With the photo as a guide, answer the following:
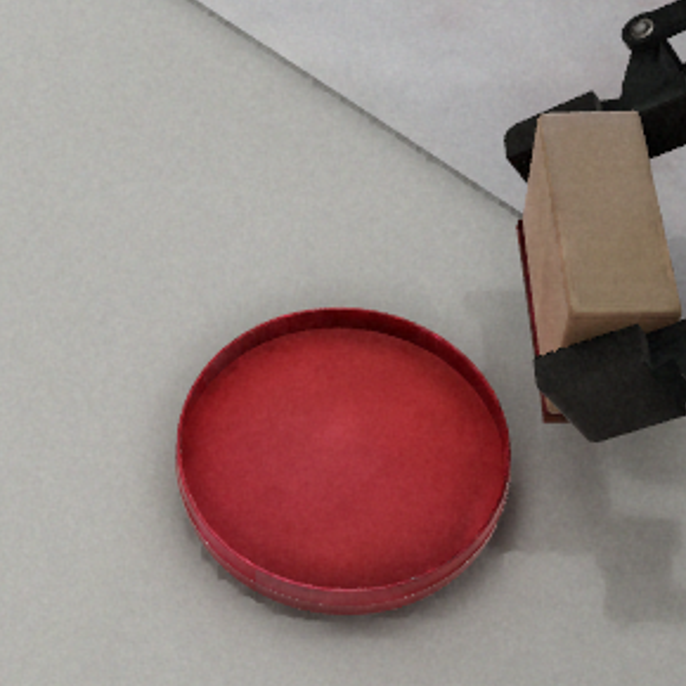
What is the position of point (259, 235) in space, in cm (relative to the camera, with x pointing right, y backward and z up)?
(-1.9, -31.6, 2.4)

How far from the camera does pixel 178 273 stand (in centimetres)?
30.9

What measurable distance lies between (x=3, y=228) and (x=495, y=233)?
0.109m

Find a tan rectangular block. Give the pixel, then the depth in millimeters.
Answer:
(592, 225), 240 millimeters

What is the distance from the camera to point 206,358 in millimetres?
297

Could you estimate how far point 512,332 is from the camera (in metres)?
0.303

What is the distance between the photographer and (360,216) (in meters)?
0.320

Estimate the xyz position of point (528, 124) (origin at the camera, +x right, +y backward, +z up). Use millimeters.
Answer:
(34, -267, 40)

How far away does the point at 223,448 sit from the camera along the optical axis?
27.5 centimetres

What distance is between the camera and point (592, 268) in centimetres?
23.4

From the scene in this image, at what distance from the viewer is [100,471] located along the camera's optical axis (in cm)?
28.0

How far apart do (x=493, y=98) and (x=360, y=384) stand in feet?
0.304

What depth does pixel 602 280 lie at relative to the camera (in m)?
0.233
